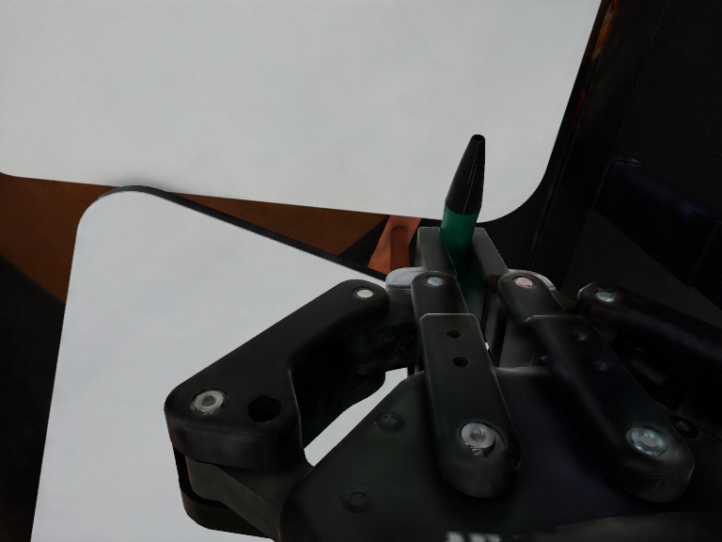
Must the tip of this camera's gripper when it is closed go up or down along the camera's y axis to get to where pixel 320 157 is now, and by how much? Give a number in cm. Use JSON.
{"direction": "up", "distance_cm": 6.2}

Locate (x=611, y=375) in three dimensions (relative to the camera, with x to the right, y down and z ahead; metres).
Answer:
(0.044, 0.018, 0.089)

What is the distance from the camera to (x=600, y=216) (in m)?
1.003

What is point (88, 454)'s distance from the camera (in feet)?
1.329

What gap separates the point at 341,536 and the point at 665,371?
0.090 meters

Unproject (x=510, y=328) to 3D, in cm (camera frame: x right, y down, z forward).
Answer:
(3.5, 1.4, 12.0)

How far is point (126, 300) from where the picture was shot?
33.7 centimetres

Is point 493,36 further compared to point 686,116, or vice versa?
point 686,116

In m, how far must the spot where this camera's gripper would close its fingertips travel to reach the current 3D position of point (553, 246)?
0.827

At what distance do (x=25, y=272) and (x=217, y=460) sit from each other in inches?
45.91

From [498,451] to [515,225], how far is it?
98.5 cm

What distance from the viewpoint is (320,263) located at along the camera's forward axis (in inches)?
12.86

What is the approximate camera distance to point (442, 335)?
0.324 feet

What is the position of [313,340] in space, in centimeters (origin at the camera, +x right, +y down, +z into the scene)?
(-1.0, 1.4, 10.5)

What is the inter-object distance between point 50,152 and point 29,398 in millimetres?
1145

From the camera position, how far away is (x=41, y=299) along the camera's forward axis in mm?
1074

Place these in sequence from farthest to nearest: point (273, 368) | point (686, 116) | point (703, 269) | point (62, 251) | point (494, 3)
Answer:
point (62, 251)
point (686, 116)
point (703, 269)
point (494, 3)
point (273, 368)

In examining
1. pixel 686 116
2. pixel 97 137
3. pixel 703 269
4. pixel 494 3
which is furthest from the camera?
pixel 686 116

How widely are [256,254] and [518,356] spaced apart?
233 millimetres

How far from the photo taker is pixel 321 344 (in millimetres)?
107

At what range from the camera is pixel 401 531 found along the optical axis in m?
0.069

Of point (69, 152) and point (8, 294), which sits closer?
point (69, 152)

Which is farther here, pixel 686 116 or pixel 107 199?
pixel 686 116

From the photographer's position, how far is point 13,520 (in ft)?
4.604

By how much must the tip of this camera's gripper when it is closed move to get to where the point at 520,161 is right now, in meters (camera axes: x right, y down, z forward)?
(0.067, -0.060, 0.134)

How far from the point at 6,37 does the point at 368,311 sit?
279mm

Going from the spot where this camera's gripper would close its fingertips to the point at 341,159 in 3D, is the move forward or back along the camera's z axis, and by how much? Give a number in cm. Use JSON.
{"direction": "forward", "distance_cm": 13.1}
